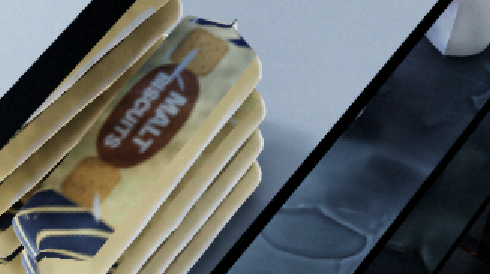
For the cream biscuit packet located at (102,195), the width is 6.2 cm.
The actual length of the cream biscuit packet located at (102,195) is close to 19.6 cm.
